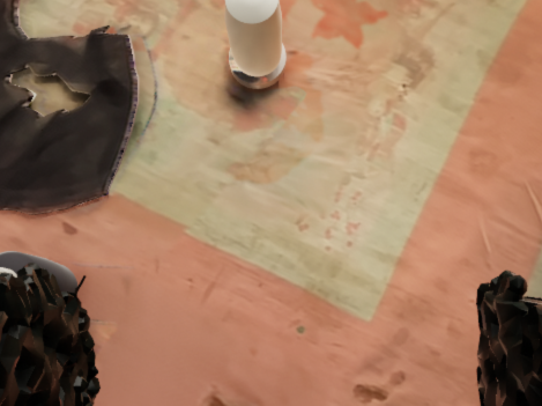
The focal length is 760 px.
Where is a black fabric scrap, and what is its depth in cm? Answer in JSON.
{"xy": [74, 161], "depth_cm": 38.1}
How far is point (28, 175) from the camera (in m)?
0.380
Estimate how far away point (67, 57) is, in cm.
38.9
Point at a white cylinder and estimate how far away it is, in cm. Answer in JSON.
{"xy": [258, 45], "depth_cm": 33.3}
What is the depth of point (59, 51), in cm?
39.0
